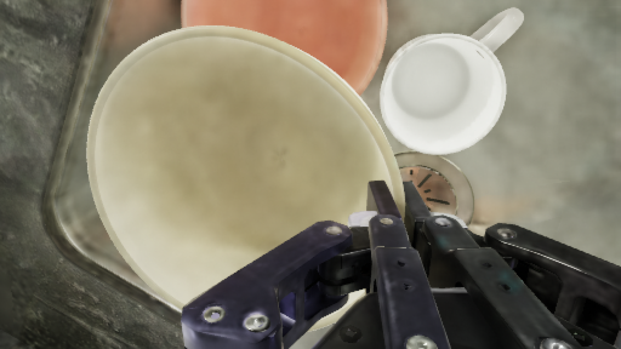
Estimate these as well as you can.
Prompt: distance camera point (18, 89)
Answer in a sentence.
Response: Point (18, 89) appears at a camera distance of 9.6 inches.

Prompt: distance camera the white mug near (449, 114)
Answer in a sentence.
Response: The white mug near (449, 114) appears at a camera distance of 12.7 inches.

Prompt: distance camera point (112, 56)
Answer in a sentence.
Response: Point (112, 56) appears at a camera distance of 9.9 inches.

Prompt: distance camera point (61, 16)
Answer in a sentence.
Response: Point (61, 16) appears at a camera distance of 8.7 inches.

